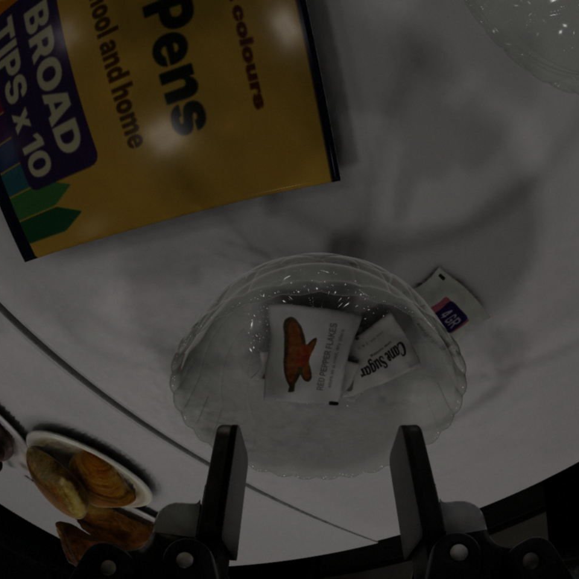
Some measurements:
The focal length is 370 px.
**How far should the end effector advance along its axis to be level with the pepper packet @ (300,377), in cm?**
about 6.3 centimeters

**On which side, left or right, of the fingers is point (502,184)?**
right

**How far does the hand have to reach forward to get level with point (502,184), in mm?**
about 79 millimeters

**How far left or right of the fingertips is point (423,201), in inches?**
1.8 inches right

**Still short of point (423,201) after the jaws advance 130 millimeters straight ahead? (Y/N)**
N

